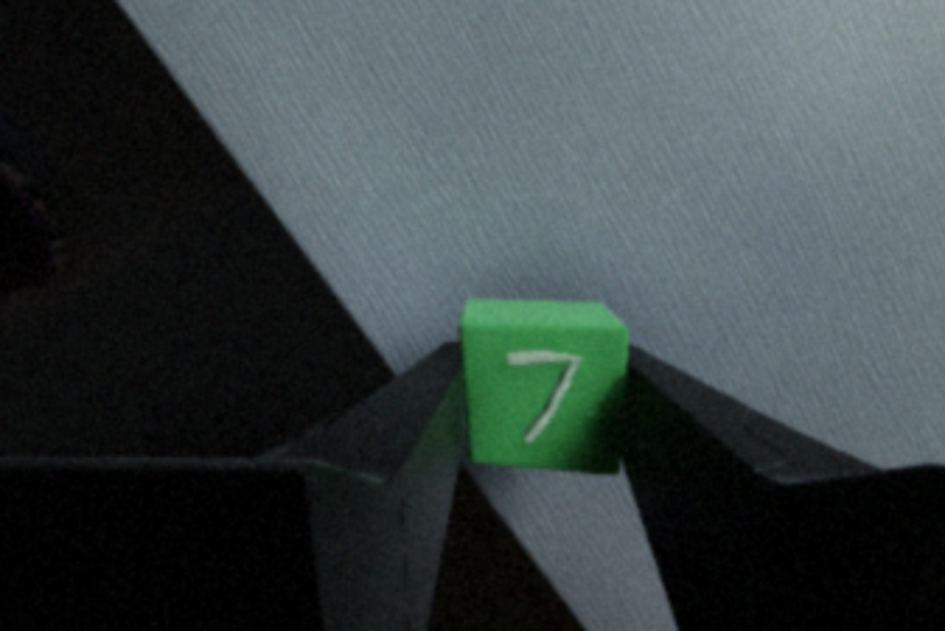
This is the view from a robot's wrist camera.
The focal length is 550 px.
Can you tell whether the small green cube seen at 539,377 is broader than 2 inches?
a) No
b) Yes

a

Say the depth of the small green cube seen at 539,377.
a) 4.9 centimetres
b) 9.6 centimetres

b

